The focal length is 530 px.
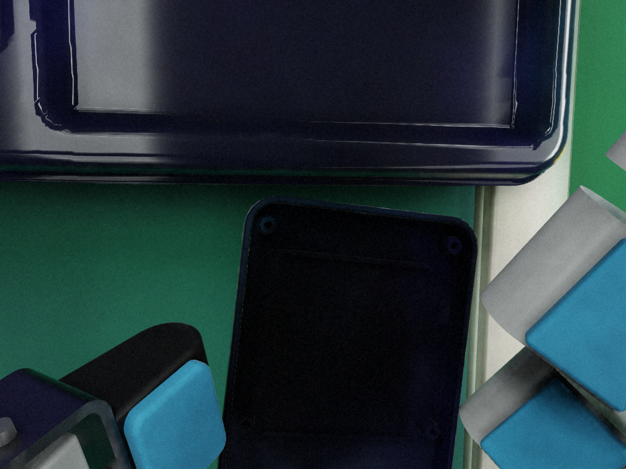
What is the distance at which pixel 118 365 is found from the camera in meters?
0.096

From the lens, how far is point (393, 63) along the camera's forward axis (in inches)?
6.58

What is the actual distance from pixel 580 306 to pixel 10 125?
130 millimetres

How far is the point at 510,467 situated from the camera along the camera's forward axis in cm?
10.7

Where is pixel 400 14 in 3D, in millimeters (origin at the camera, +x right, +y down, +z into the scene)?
(27, -69, 166)

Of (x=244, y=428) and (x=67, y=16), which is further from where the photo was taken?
(x=67, y=16)

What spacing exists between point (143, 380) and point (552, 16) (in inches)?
6.38

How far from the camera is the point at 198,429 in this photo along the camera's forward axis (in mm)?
97

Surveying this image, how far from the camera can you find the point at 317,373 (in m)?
0.120

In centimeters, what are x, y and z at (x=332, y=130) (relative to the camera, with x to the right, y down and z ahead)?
(0.6, -3.1, 15.9)

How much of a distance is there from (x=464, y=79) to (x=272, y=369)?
0.115 metres

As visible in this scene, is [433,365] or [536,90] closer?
[433,365]

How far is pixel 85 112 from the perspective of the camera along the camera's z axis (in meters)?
0.144

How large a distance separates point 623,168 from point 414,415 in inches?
3.04

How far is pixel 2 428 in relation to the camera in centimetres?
7.3

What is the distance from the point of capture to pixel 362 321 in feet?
0.398

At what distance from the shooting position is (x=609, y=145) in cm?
23.4

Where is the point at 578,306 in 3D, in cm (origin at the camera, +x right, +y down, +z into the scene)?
(4.0, 1.1, 7.9)

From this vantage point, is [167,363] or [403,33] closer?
[167,363]

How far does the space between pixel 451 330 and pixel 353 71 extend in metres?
0.085

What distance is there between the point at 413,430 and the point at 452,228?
0.158 feet

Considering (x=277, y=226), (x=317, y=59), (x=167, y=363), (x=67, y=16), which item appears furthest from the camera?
(x=317, y=59)

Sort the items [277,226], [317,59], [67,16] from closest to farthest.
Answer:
[277,226] → [67,16] → [317,59]
